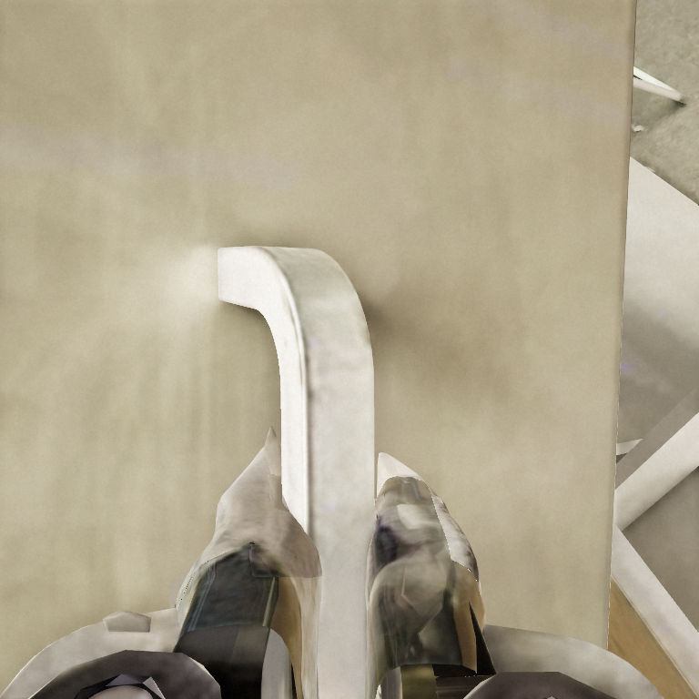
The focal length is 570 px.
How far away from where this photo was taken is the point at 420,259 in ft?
0.330

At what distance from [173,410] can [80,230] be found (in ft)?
0.088

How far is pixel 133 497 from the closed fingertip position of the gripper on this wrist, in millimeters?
30

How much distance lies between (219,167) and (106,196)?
0.052ft

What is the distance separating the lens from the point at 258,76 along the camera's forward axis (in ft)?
0.272

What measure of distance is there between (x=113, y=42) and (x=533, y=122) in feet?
0.254

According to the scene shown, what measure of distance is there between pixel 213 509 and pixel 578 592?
0.093 m

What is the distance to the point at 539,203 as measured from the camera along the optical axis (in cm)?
11.5

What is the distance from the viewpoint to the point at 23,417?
7.1 centimetres

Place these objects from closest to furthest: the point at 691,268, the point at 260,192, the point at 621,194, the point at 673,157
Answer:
1. the point at 260,192
2. the point at 621,194
3. the point at 691,268
4. the point at 673,157

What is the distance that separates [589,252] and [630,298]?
53.1 cm

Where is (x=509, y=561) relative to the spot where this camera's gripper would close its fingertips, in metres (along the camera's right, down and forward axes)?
(0.034, 0.014, 0.042)

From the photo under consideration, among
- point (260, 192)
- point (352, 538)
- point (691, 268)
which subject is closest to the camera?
point (352, 538)

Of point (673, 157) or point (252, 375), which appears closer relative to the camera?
point (252, 375)

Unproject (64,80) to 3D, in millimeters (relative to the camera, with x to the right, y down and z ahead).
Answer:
(-35, -33, 70)

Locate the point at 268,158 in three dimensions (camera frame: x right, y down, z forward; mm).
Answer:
(-12, -28, 85)

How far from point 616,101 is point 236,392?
10.5 centimetres

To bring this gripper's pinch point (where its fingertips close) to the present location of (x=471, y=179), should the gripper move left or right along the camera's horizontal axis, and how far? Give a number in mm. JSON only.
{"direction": "right", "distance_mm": 23}

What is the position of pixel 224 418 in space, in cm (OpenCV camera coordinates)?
(-1.8, 1.0, 8.4)

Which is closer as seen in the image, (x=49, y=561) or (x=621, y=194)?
(x=49, y=561)

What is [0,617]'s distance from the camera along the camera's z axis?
0.235 ft

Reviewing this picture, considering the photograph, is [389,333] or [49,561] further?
[389,333]

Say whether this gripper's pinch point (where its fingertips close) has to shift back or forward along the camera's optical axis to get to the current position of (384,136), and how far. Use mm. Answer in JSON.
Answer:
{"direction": "forward", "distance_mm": 18}

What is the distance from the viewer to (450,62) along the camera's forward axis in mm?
101

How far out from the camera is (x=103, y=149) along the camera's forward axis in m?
0.073

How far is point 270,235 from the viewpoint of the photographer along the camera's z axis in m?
0.086

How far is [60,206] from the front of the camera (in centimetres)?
7.1
